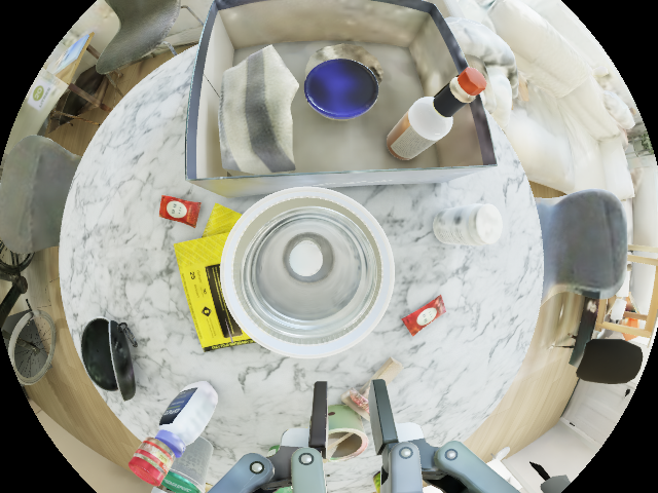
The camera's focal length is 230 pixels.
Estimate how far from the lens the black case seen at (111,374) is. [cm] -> Around 27cm.
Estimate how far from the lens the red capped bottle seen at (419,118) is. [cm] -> Around 20cm.
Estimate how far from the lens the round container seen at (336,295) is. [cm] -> Around 22cm.
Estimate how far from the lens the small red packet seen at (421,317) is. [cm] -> Around 31cm.
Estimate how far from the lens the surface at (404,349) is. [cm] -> Around 32cm.
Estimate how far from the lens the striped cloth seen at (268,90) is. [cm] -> Around 19cm.
